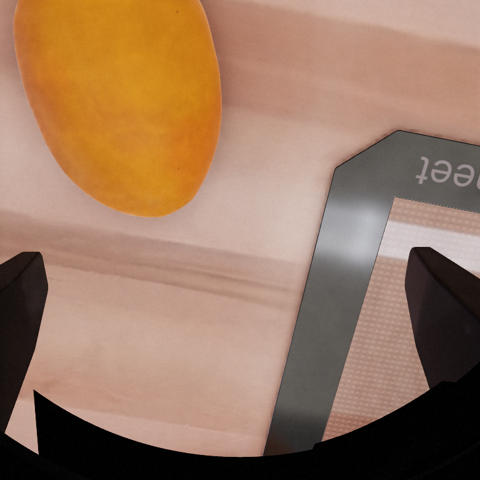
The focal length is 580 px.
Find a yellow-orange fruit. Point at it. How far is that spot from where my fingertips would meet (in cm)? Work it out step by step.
Where the fingertips would meet: pixel (224, 274), depth ≈ 12.6 cm
Yellow-orange fruit: pixel (138, 138), depth ≈ 15.8 cm
Forward = object depth - fingertip depth = 15.8 - 12.6 = 3.2 cm
Right of the fingertips ≈ -2.4 cm
Down from the fingertips ≈ -3.5 cm
Distance = √(forward² + right² + down²) = √(3.2² + (-2.4)² + (-3.5)²) = 5.3 cm
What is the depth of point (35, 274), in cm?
11.8
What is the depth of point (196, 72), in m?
0.163
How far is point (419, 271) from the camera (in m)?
0.116
